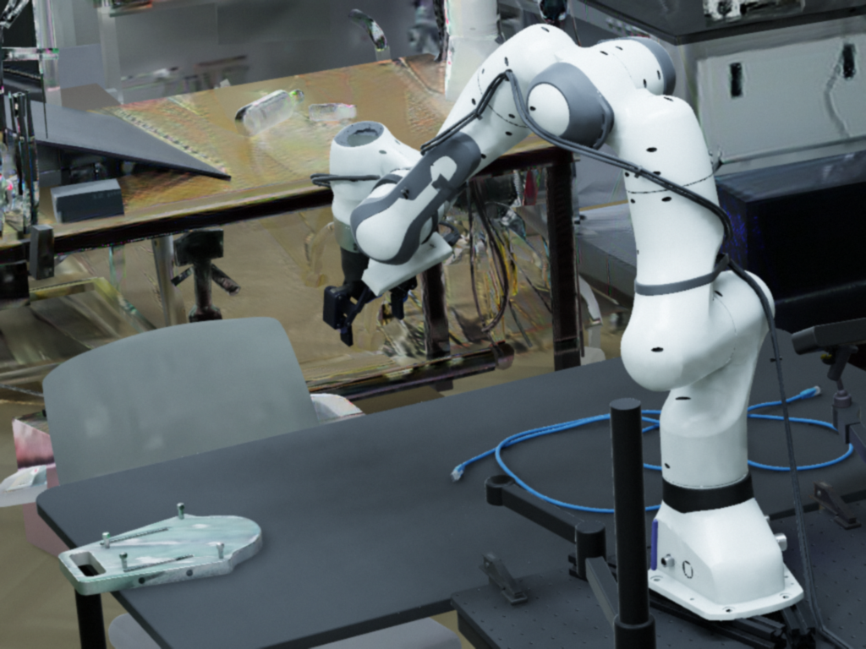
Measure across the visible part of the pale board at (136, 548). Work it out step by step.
Physical size: about 28.6 cm
Edge pixels: (58, 561), (261, 529)
Size in pixels = sqrt((261 - 58)^2 + (561 - 529)^2) = 206 px
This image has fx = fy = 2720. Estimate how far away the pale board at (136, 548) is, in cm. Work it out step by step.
Distance from the camera = focal length * physical size / size in pixels = 2720 * 28.6 / 206 = 377.6 cm
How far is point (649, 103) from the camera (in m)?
3.349
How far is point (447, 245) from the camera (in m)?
3.792
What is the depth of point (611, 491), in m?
3.939
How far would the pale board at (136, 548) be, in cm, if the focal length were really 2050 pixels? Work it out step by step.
Distance from the camera = focal length * physical size / size in pixels = 2050 * 28.6 / 206 = 284.6 cm
